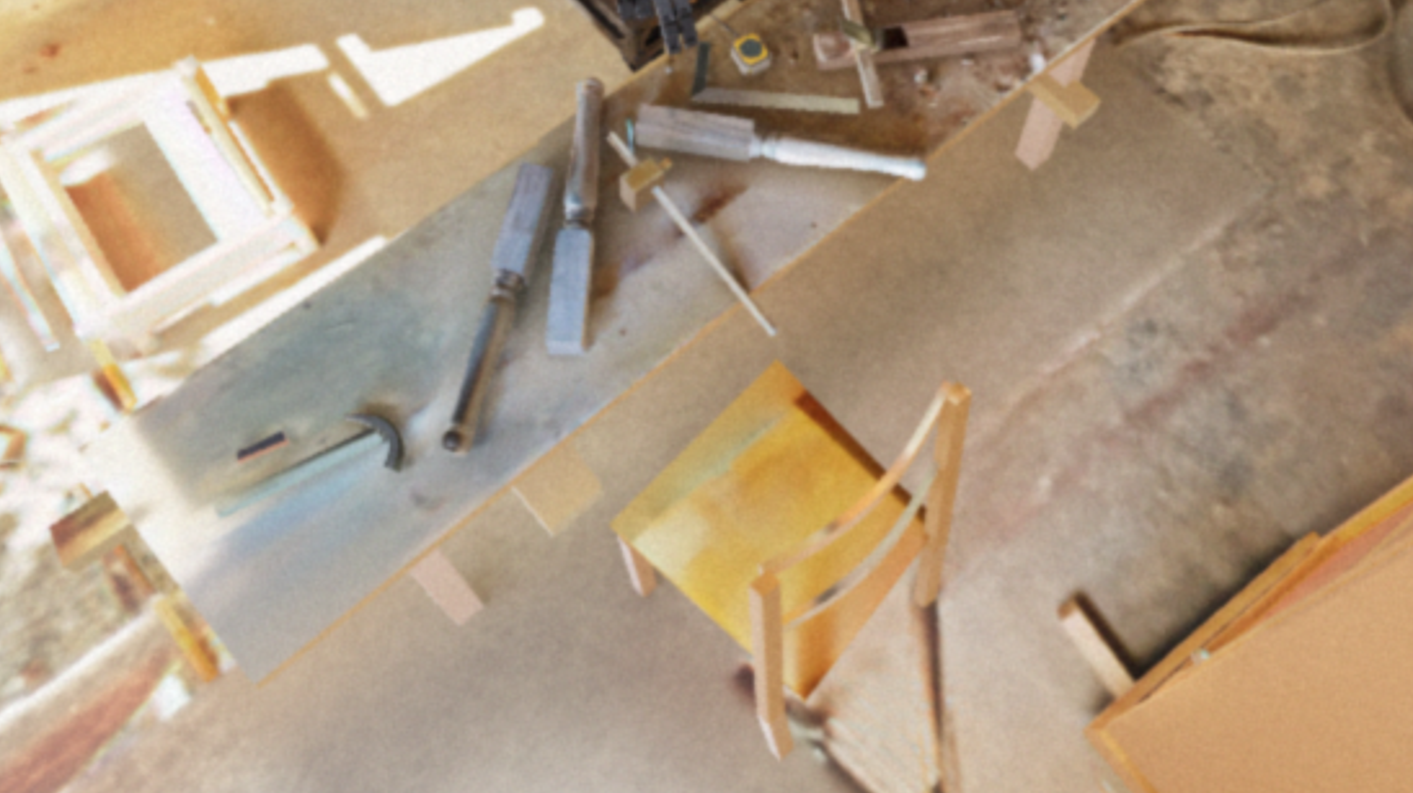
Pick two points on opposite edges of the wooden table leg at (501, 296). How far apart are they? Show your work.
True size ~ 51.8 cm
Edge pixels: (453, 454), (542, 165)
Size in the image = sqrt((542 - 453)**2 + (454 - 165)**2) = 302 px
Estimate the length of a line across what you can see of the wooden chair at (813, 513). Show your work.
True size ~ 42.5 cm
Edge pixels: (718, 418), (890, 591)
Size in the image = sqrt((890 - 718)**2 + (591 - 418)**2) = 244 px
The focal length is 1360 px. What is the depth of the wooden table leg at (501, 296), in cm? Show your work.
Distance = focal length * true size / size in the image = 1360 * 51.8 / 302 = 233.3 cm
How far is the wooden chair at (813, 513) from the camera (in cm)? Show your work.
Distance = focal length * true size / size in the image = 1360 * 42.5 / 244 = 236.9 cm
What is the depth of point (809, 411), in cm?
245.9
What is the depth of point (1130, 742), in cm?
246.3
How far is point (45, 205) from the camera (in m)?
2.942
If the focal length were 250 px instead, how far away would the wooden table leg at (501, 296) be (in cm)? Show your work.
Distance = focal length * true size / size in the image = 250 * 51.8 / 302 = 42.9 cm
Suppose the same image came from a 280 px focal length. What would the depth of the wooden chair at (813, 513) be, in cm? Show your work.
Distance = focal length * true size / size in the image = 280 * 42.5 / 244 = 48.8 cm
